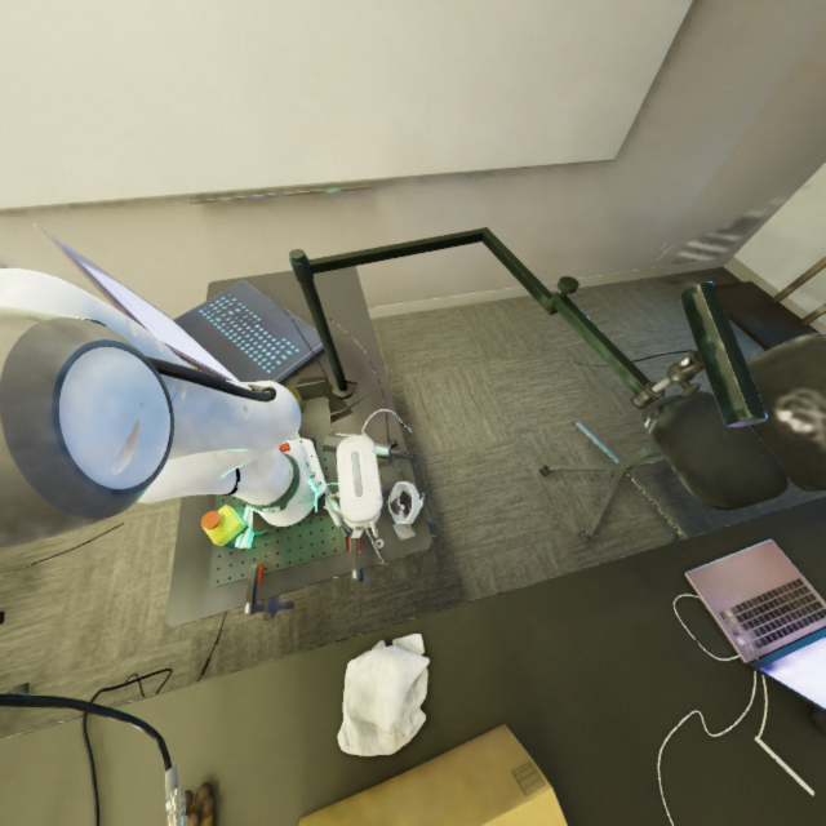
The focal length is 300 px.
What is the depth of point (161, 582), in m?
1.44
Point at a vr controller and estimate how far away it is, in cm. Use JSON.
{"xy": [400, 506], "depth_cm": 67.7}
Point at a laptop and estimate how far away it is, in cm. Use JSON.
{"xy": [767, 608], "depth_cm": 80.7}
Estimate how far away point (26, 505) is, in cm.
11.0
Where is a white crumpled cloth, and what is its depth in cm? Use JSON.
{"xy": [373, 731], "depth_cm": 66.8}
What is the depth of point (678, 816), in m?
0.62
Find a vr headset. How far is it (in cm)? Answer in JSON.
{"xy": [364, 500], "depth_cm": 56.5}
